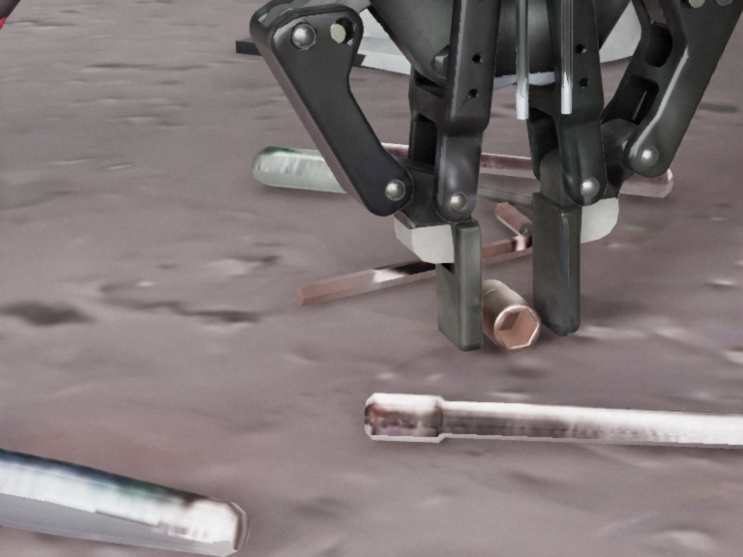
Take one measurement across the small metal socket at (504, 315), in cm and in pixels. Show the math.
Physical span ≈ 1.5 cm
Edges: (486, 334), (522, 297)
Span in pixels = sqrt((522 - 486)^2 + (334 - 297)^2) = 52 px
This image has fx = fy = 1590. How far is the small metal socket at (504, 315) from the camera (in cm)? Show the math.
Depth = focal length * physical span / span in pixels = 1590 * 1.5 / 52 = 45.9 cm
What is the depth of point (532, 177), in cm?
61.9
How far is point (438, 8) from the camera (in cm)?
40.6
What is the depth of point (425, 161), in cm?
44.0
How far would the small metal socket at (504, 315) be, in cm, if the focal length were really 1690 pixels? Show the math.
Depth = focal length * physical span / span in pixels = 1690 * 1.5 / 52 = 48.8 cm
